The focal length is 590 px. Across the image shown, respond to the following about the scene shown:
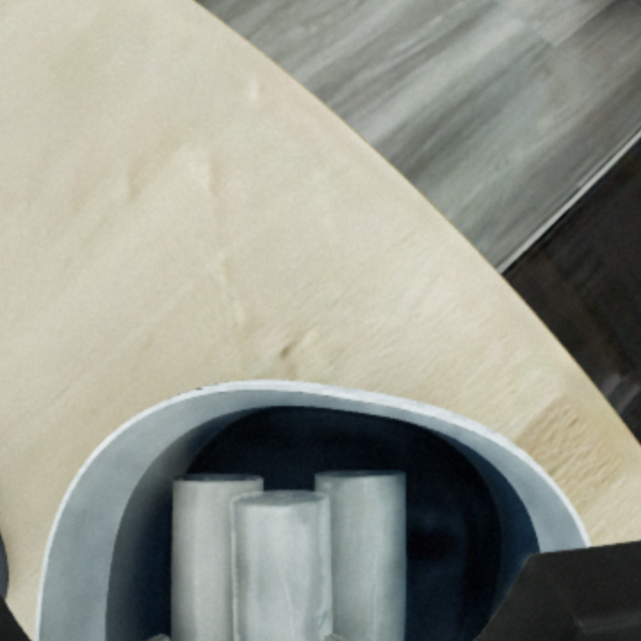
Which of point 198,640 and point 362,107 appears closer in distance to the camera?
point 198,640

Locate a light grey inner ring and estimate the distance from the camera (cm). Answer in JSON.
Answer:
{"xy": [66, 599], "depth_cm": 12.8}

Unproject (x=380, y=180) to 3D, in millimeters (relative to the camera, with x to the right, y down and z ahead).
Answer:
(25, -57, 237)

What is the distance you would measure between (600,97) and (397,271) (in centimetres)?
119.3

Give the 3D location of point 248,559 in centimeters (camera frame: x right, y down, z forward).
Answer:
(-2.1, 7.2, 16.5)

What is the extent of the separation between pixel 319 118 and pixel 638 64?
50.59 inches

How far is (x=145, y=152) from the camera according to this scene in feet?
0.814

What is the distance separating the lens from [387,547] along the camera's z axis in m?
0.184

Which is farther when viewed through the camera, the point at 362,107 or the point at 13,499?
the point at 362,107

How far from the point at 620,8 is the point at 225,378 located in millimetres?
1470

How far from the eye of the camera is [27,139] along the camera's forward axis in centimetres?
25.6

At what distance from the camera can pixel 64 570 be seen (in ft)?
0.414

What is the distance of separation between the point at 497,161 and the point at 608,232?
0.265 meters

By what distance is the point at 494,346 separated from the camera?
223 millimetres

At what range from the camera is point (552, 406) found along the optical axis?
21.7 centimetres

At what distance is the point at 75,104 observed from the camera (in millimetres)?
257

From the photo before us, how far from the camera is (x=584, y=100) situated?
1147 mm
